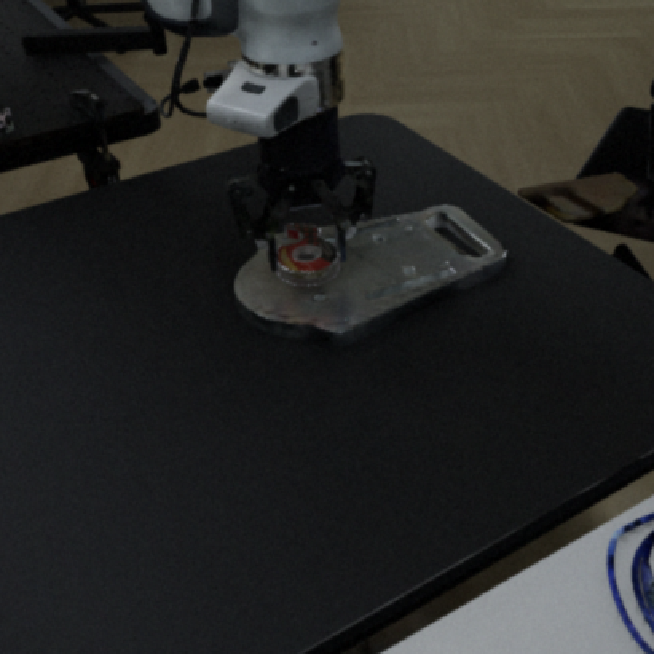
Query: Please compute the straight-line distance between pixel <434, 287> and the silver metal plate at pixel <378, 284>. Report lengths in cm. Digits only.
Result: 5.6
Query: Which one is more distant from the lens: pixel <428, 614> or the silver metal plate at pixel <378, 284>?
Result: pixel <428, 614>
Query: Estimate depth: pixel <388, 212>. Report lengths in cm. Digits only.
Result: 102.0
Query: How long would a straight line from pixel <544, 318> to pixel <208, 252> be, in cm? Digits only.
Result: 37.5
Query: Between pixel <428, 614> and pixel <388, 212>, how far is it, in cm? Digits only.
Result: 73.9
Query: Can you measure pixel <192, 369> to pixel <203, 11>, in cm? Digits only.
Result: 32.0
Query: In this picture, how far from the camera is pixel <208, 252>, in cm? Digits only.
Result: 97.0
